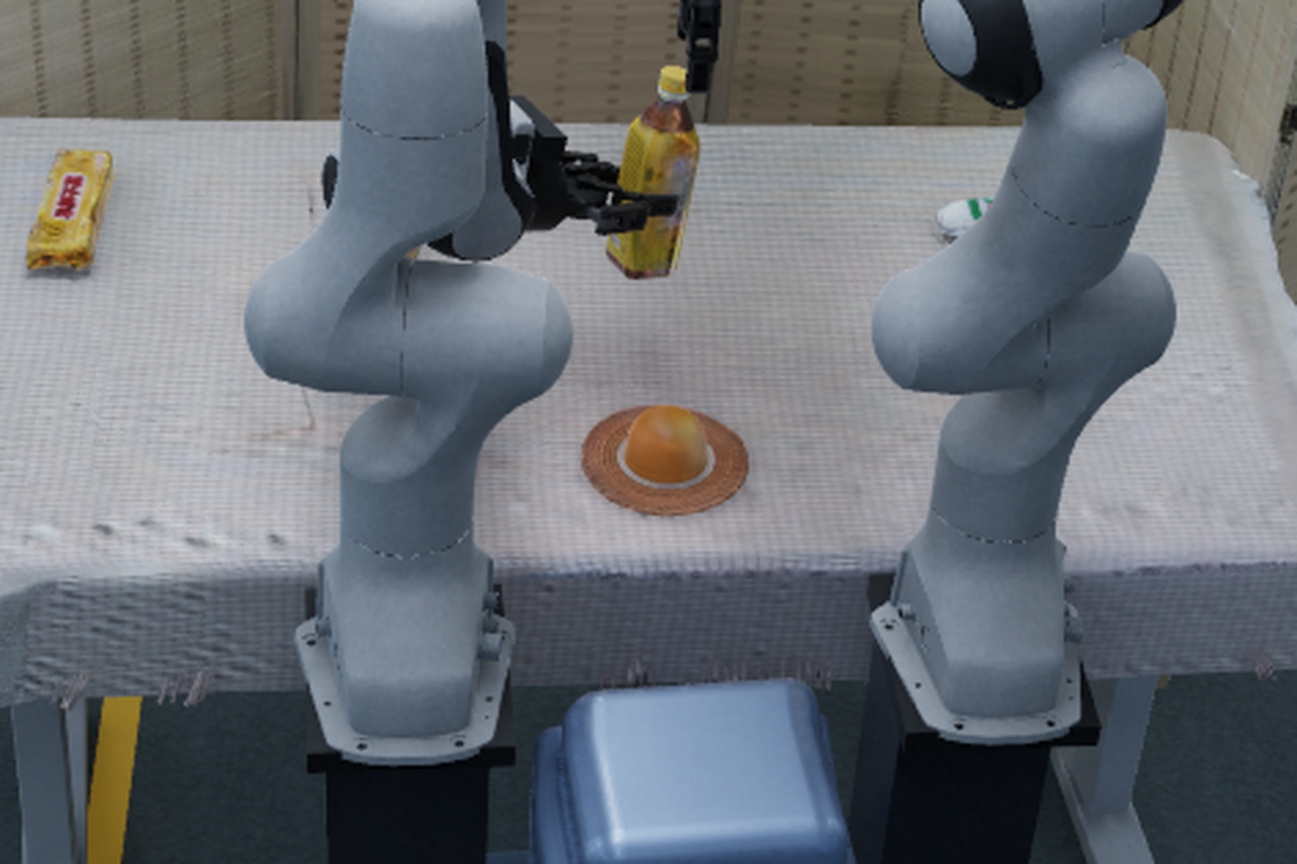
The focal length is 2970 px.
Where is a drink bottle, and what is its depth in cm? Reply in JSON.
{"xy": [648, 163], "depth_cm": 278.6}
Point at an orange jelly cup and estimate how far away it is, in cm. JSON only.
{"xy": [656, 440], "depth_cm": 274.7}
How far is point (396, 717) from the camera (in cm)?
243.2
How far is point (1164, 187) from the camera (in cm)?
325.2
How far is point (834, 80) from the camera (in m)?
3.728
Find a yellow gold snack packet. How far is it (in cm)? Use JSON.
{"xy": [47, 242], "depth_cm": 292.9}
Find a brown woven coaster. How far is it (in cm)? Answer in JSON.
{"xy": [596, 442], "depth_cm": 280.3}
